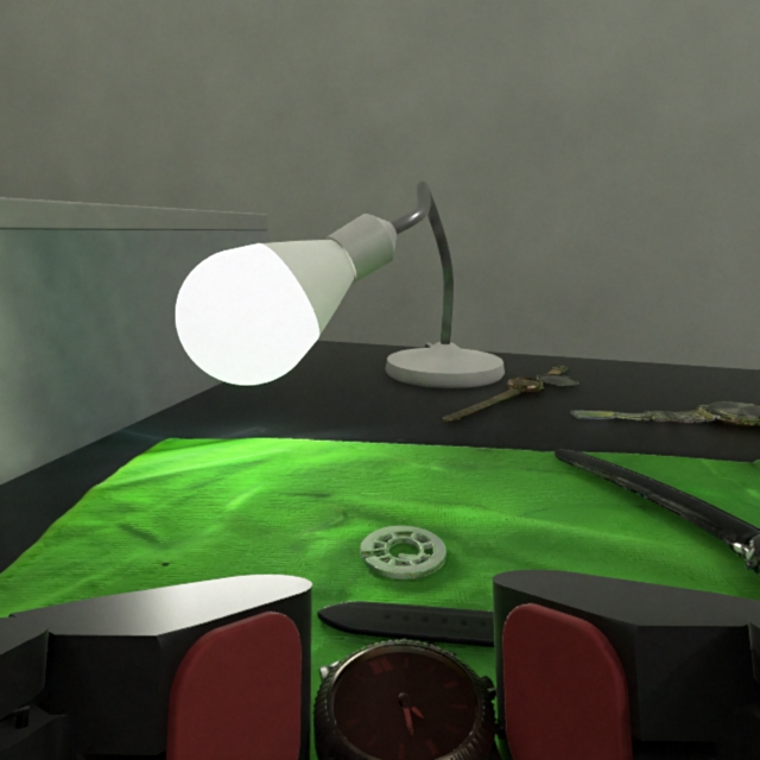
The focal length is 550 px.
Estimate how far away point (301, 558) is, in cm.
24.0
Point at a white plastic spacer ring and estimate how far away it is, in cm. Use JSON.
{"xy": [401, 570], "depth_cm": 22.6}
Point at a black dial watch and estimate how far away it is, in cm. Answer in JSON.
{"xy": [667, 495], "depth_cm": 28.0}
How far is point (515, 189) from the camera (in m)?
1.03
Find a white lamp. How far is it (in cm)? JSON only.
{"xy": [240, 309], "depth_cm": 31.2}
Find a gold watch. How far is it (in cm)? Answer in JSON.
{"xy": [537, 385], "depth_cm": 48.9}
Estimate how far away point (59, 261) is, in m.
0.40
